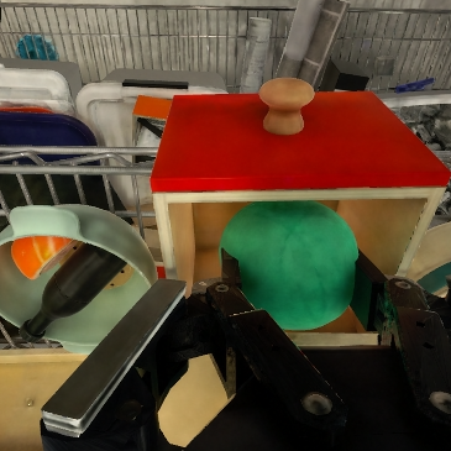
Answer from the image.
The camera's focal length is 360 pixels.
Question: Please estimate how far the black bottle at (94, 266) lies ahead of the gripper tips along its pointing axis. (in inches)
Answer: 2.2

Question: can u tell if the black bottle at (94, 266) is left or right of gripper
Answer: left

